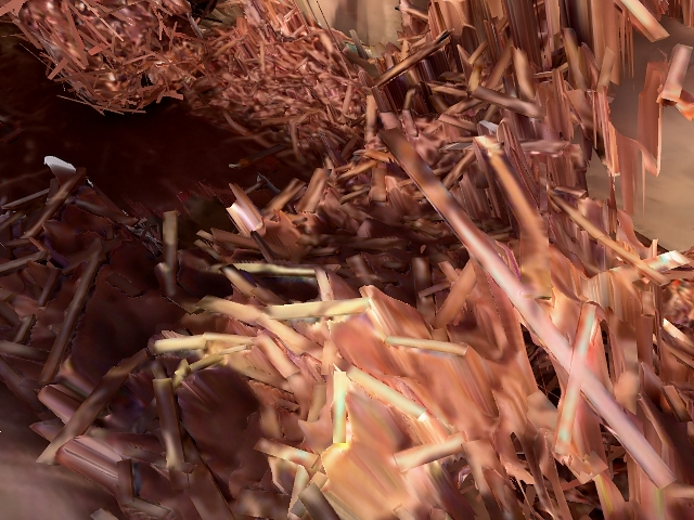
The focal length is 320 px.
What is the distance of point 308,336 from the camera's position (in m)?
0.069

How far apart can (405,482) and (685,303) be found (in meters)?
0.103

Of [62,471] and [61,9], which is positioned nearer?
[62,471]

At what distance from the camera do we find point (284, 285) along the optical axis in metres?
0.083

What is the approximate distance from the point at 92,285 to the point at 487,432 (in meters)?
0.108

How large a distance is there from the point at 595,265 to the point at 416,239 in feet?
0.155

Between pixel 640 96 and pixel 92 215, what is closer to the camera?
pixel 640 96

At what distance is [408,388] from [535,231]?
1.76 inches

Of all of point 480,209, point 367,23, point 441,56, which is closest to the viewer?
point 480,209

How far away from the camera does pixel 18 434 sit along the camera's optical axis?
0.071 meters

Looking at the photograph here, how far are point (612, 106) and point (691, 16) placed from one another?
3.2 cm

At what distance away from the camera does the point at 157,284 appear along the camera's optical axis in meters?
0.097

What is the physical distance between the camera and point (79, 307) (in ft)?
0.267

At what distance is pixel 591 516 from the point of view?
78mm

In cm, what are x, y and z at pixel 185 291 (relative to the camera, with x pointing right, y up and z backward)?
(-4.4, -0.9, -8.7)

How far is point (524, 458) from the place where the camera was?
0.084 meters

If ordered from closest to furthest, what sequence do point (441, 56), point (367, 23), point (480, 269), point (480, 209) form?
point (480, 269) < point (480, 209) < point (441, 56) < point (367, 23)

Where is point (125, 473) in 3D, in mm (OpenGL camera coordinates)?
(-48, -47, -70)

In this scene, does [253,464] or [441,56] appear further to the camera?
[441,56]

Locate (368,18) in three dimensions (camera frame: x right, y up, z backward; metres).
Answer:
(0.011, 0.123, -0.163)

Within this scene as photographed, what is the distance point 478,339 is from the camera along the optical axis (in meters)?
0.071

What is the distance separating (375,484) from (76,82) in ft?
0.639

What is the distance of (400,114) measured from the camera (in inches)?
4.45
